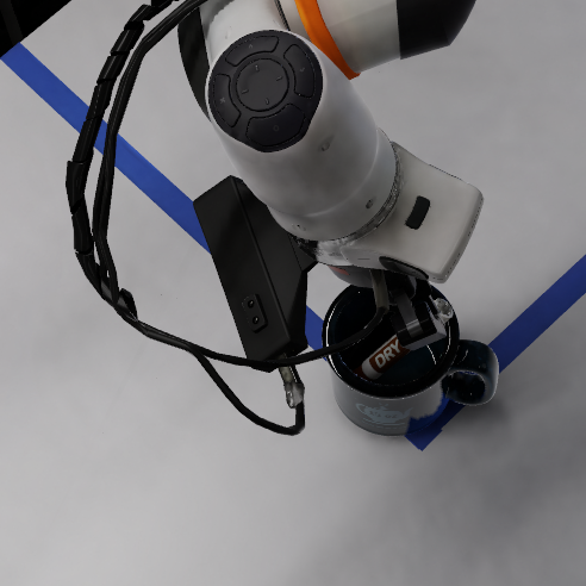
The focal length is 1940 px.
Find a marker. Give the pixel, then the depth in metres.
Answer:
[392, 350], 1.493 metres

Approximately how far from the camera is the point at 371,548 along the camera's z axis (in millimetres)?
1497

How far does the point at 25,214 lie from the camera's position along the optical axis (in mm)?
1646

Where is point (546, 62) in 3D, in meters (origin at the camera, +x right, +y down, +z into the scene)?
(0.218, -0.198, 1.681)

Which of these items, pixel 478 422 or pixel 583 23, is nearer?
pixel 478 422

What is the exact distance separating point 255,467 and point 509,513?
0.662ft

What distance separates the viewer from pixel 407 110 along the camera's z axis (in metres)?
1.668

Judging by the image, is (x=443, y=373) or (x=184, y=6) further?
(x=443, y=373)

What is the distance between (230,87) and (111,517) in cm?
50.5

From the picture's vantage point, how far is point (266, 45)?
1.125 meters

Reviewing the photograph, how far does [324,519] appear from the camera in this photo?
1.509 m

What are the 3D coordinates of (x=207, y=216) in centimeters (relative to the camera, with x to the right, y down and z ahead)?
(-5.8, -5.2, 131.2)

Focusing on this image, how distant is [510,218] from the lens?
1.616m

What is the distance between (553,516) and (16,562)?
0.419m

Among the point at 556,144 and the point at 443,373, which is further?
the point at 556,144

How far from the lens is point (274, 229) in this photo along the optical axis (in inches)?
50.65

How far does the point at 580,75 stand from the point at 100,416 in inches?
19.89

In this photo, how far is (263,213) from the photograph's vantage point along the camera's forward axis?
1.292 meters
